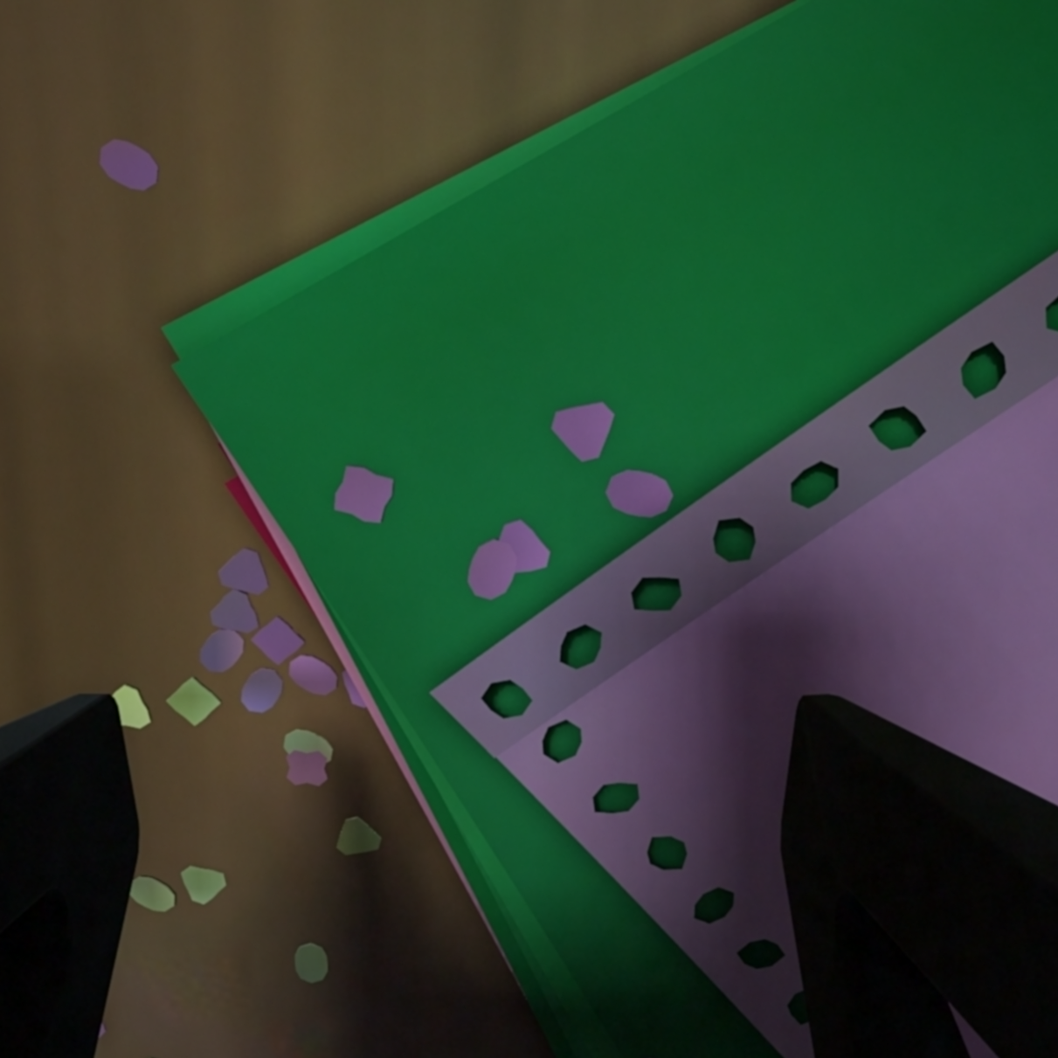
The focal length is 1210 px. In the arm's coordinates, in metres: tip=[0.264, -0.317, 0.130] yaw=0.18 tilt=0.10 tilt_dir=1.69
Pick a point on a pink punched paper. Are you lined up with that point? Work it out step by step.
Pink punched paper: pixel (837, 439)
Spot straight below the gripper: (470, 556)
Gap right in the image ≈ 0.038 m
Gap up in the image ≈ 0.013 m
Image right, in the arm's axes = (cos(yaw), sin(yaw)) = (cos(0.18), sin(0.18)) = (0.984, 0.179)
Image up, in the arm's axes = (-sin(yaw), cos(yaw)) = (-0.179, 0.984)
Move = gap right × image right + gap up × image up = 0.038 × (0.984, 0.179) + 0.013 × (-0.179, 0.984) = (0.035, 0.020) m
New position = tip + move = (0.264, -0.317) + (0.035, 0.020) = (0.299, -0.297) m
Length of the move = √(0.035² + 0.020²) = 0.040 m
Lined up (within 0.02 m)? 0.040 ≥ 0.02, so no
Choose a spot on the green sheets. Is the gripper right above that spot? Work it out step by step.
Green sheets: pixel (584, 1033)
Spot straight below the gripper: (470, 556)
Gap right in the image ≈ 0.014 m
Gap up in the image ≈ -0.066 m
Image right, in the arm's axes = (cos(yaw), sin(yaw)) = (cos(0.18), sin(0.18)) = (0.984, 0.179)
Image up, in the arm's axes = (-sin(yaw), cos(yaw)) = (-0.179, 0.984)
Move = gap right × image right + gap up × image up = 0.014 × (0.984, 0.179) + (-0.066) × (-0.179, 0.984) = (0.026, -0.062) m
New position = tip + move = (0.264, -0.317) + (0.026, -0.062) = (0.290, -0.379) m
Length of the move = √(0.026² + (-0.062)²) = 0.067 m
Lined up (within 0.02 m)? 0.067 ≥ 0.02, so no
